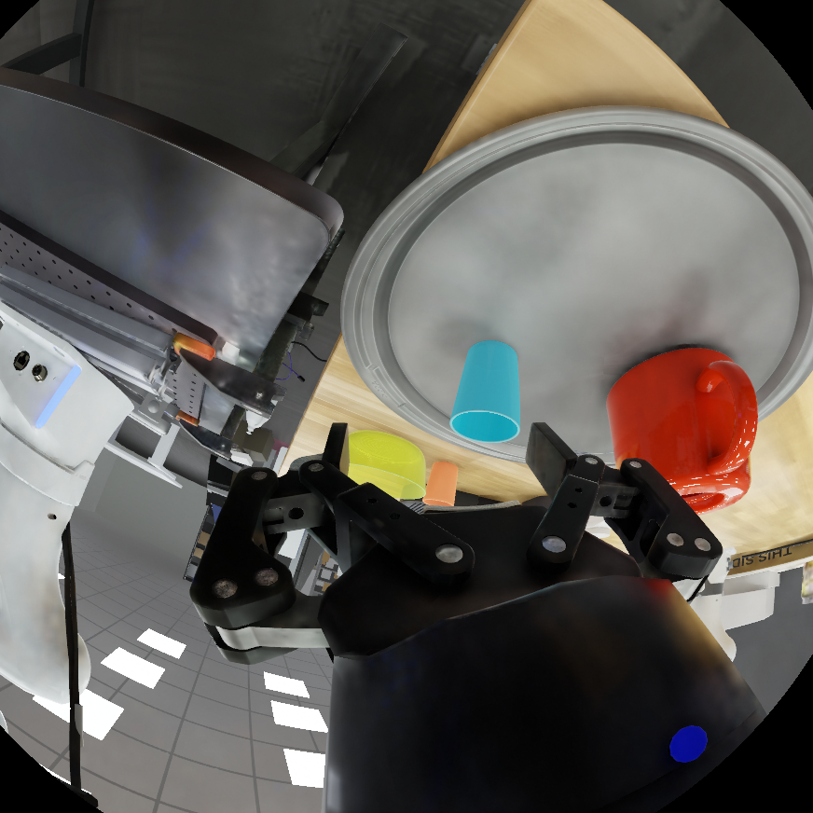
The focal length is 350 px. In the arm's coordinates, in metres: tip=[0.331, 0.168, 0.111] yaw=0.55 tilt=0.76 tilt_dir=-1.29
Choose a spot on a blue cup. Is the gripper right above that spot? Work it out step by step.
Blue cup: at (499, 382)
Where the gripper would land: (457, 323)
Gap right in the picture ≈ 0.030 m
Gap up in the picture ≈ -0.003 m
Picture right, in the arm's axes = (cos(yaw), sin(yaw)) = (cos(0.55), sin(0.55)) = (0.853, 0.523)
Picture up, in the arm's axes = (-sin(yaw), cos(yaw)) = (-0.523, 0.853)
Move = gap right × picture right + gap up × picture up = 0.030 × (0.853, 0.523) + (-0.003) × (-0.523, 0.853) = (0.027, 0.013) m
Goal = tip + move = (0.331, 0.168) + (0.027, 0.013) = (0.358, 0.181) m
Distance to move = √(0.027² + 0.013²) = 0.030 m
Lined up (within 0.02 m)? 0.030 ≥ 0.02, so no
